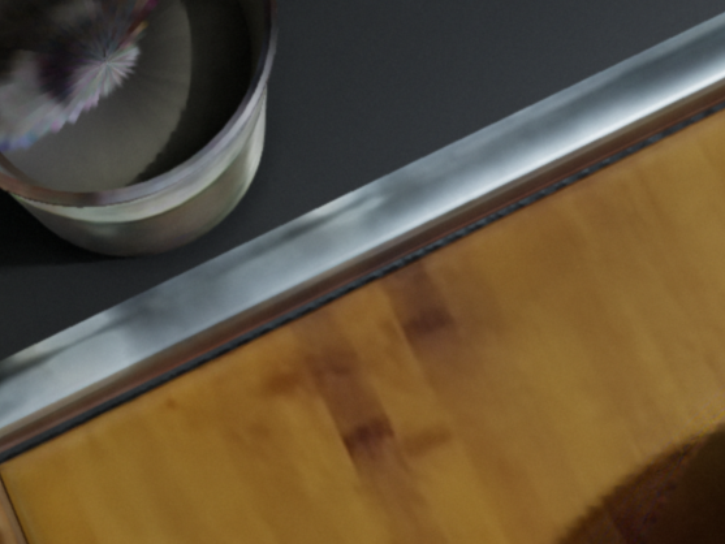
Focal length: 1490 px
| range to the point at (708, 391) | 63 centimeters |
| the point at (146, 56) or the point at (704, 392) farther away | the point at (704, 392) |
| Distance (the point at (64, 260), the point at (704, 392)) | 27 centimeters |
